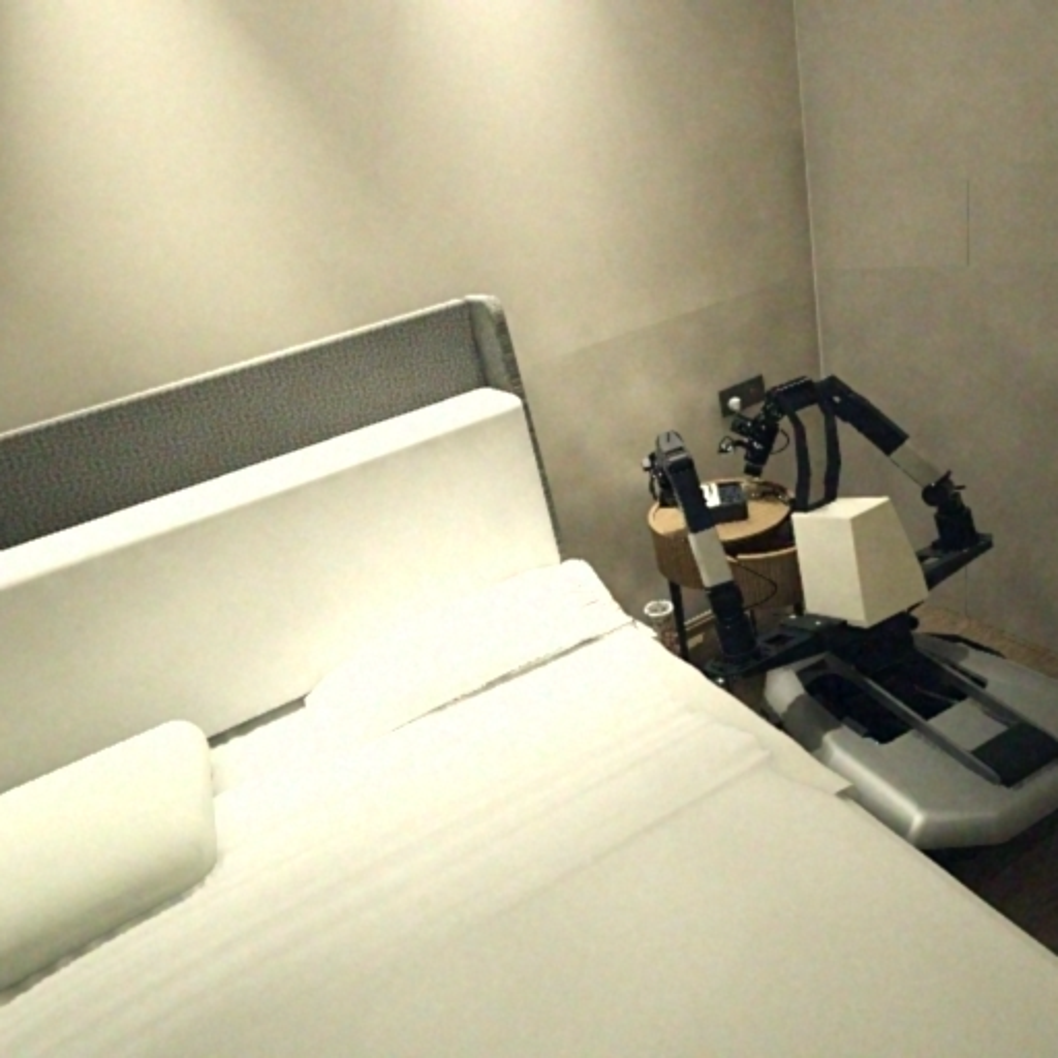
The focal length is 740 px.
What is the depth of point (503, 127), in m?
1.809
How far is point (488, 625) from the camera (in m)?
1.638
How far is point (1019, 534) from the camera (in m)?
2.030
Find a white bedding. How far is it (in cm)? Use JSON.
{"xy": [548, 623], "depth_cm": 166.0}
